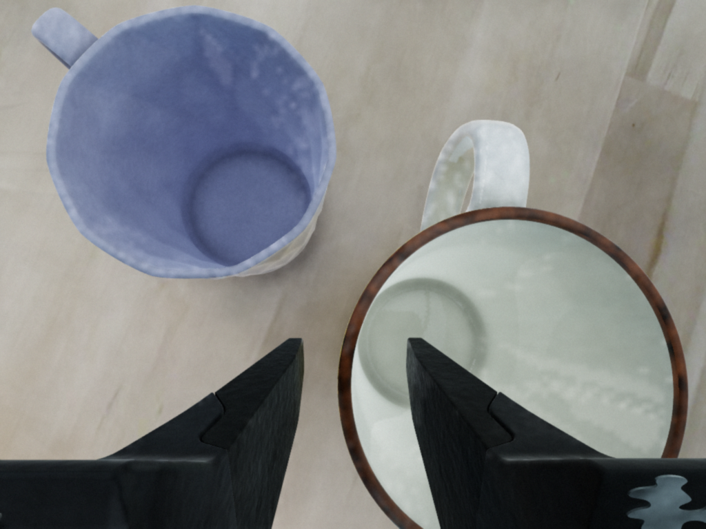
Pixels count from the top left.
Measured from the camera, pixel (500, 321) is 198 mm away.
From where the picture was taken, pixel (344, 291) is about 224 mm away.
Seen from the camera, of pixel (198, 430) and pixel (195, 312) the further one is pixel (195, 312).
